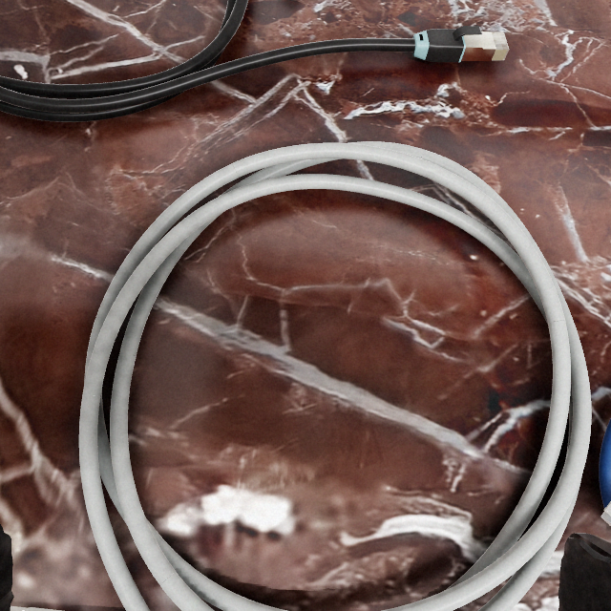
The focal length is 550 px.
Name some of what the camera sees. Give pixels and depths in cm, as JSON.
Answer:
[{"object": "black ethernet cable", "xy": [429, 46], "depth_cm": 25.5}, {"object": "grey ethernet cable", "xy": [505, 554], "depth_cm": 18.4}]

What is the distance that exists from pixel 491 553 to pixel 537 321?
9.2cm

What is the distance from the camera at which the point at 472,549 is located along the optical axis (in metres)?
0.196

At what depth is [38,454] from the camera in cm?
19.7

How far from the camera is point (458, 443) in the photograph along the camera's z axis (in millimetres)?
208

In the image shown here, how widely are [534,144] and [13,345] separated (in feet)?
0.780

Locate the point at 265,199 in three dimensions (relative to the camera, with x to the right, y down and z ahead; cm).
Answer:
(-1.7, -4.6, 23.7)

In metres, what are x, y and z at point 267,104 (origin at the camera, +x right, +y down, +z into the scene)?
(-0.017, -0.092, 0.253)

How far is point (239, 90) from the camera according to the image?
25.5cm

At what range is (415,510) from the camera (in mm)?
200

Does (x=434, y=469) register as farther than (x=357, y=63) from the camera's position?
No

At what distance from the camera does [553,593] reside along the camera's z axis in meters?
0.193

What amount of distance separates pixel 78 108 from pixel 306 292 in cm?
12.4

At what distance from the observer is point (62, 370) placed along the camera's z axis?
8.17 inches

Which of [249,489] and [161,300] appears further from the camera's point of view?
[161,300]

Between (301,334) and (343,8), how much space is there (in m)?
0.170

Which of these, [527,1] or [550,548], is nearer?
[550,548]

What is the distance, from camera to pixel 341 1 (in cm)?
27.7
